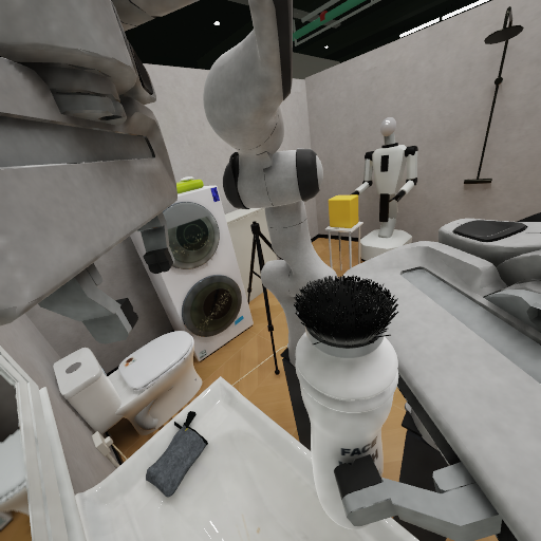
Work out which of the toilet lid @ <141, 374> and the tripod @ <259, 248> is closer to the camera. -> For the toilet lid @ <141, 374> versus the tripod @ <259, 248>, closer to the camera is the toilet lid.
The washer door @ <199, 315>: more than 160 in from the lens or not? -> no
Give me the direct distance from the washer door @ <199, 315> to the tripod @ <259, 248>. No need to be exact. -> The 3D distance between the washer door @ <199, 315> and the tripod @ <259, 248> comes to 28 in.
How far away does the lime green container @ <181, 187> sit from the point where this was shot? No need to be exact. -> The depth at the lime green container @ <181, 187> is 63 in.
For the point at <540, 292> and the dark gray cloth @ <167, 470>, whose distance to the camera is larger? -> Depth comparison of the point at <540, 292> and the dark gray cloth @ <167, 470>: the farther is the dark gray cloth @ <167, 470>.
Estimate the true distance between the toilet lid @ <141, 374> and the dark gray cloth @ <167, 470>. No need to be exact. -> Straight-line distance, the toilet lid @ <141, 374> to the dark gray cloth @ <167, 470>: 37 in.
